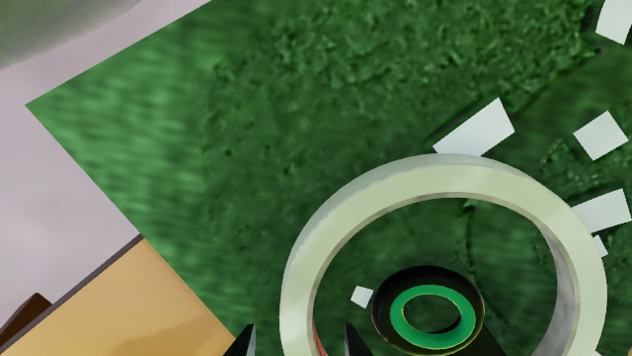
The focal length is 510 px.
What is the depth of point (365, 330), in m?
0.17
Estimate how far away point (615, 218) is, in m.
0.16
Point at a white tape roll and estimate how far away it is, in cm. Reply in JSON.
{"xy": [333, 226], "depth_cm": 14.2}
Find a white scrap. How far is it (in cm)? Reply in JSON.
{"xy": [495, 126], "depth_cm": 14.5}
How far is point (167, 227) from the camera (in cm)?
15.6
